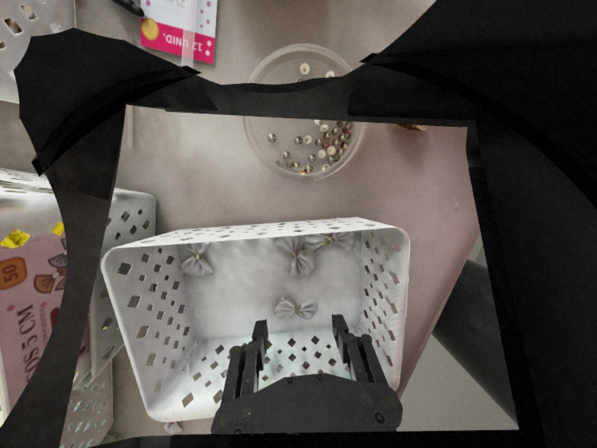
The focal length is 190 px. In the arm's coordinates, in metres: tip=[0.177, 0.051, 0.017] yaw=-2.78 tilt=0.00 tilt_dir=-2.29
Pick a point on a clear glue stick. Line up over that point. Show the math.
Clear glue stick: pixel (189, 19)
Going straight down, the gripper lands at: (297, 301)
Error right in the image ~ -0.065 m
Error up in the image ~ 0.230 m
Image right, in the arm's axes = (cos(yaw), sin(yaw)) = (cos(-2.78), sin(-2.78)) = (-0.935, -0.354)
Image up, in the arm's axes = (-sin(yaw), cos(yaw)) = (0.354, -0.935)
Move = error right * image right + error up * image up = -0.065 * (-0.935, -0.354) + 0.230 * (0.354, -0.935) = (0.142, -0.192) m
New position = tip + move = (0.177, 0.051) + (0.142, -0.192) = (0.319, -0.141) m
Length of the move = sqrt(0.142**2 + (-0.192)**2) = 0.239 m
Already lined up (within 0.02 m)? 0.239 >= 0.02, so no
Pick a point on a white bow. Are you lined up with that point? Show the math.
White bow: pixel (197, 261)
Going straight down, the gripper lands at: (297, 301)
Error right in the image ~ -0.088 m
Error up in the image ~ 0.053 m
Image right, in the arm's axes = (cos(yaw), sin(yaw)) = (cos(-2.78), sin(-2.78)) = (-0.935, -0.354)
Image up, in the arm's axes = (-sin(yaw), cos(yaw)) = (0.354, -0.935)
Move = error right * image right + error up * image up = -0.088 * (-0.935, -0.354) + 0.053 * (0.354, -0.935) = (0.101, -0.018) m
New position = tip + move = (0.177, 0.051) + (0.101, -0.018) = (0.278, 0.033) m
Length of the move = sqrt(0.101**2 + (-0.018)**2) = 0.103 m
Lined up (within 0.02 m)? 0.103 >= 0.02, so no
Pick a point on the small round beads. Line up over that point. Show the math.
Small round beads: pixel (345, 130)
Going straight down, the gripper lands at: (297, 301)
Error right in the image ~ 0.046 m
Error up in the image ~ 0.157 m
Image right, in the arm's axes = (cos(yaw), sin(yaw)) = (cos(-2.78), sin(-2.78)) = (-0.935, -0.354)
Image up, in the arm's axes = (-sin(yaw), cos(yaw)) = (0.354, -0.935)
Move = error right * image right + error up * image up = 0.046 * (-0.935, -0.354) + 0.157 * (0.354, -0.935) = (0.013, -0.163) m
New position = tip + move = (0.177, 0.051) + (0.013, -0.163) = (0.190, -0.112) m
Length of the move = sqrt(0.013**2 + (-0.163)**2) = 0.164 m
Already lined up (within 0.02 m)? 0.164 >= 0.02, so no
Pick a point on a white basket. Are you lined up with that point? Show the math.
White basket: pixel (249, 249)
Going straight down, the gripper lands at: (297, 301)
Error right in the image ~ -0.042 m
Error up in the image ~ 0.059 m
Image right, in the arm's axes = (cos(yaw), sin(yaw)) = (cos(-2.78), sin(-2.78)) = (-0.935, -0.354)
Image up, in the arm's axes = (-sin(yaw), cos(yaw)) = (0.354, -0.935)
Move = error right * image right + error up * image up = -0.042 * (-0.935, -0.354) + 0.059 * (0.354, -0.935) = (0.060, -0.040) m
New position = tip + move = (0.177, 0.051) + (0.060, -0.040) = (0.237, 0.011) m
Length of the move = sqrt(0.060**2 + (-0.040)**2) = 0.072 m
Lined up (within 0.02 m)? 0.072 >= 0.02, so no
